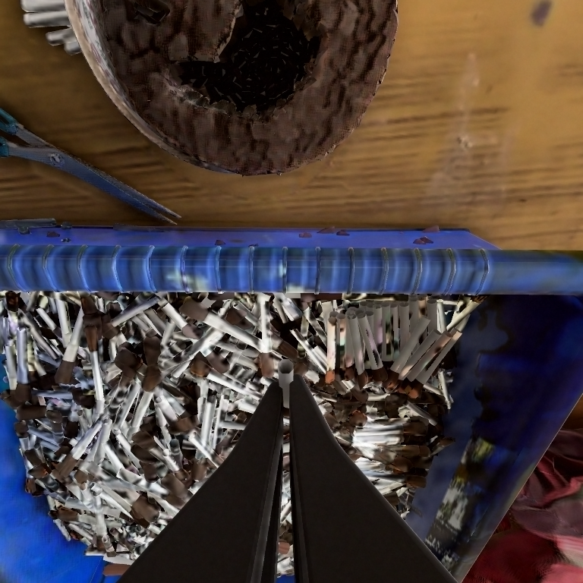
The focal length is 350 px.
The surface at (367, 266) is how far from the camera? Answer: 8.7 cm
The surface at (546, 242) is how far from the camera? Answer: 16.2 cm
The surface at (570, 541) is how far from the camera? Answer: 18.1 cm
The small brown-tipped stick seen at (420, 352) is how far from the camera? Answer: 14.2 cm
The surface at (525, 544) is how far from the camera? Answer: 20.9 cm
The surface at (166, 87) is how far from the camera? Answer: 9.7 cm
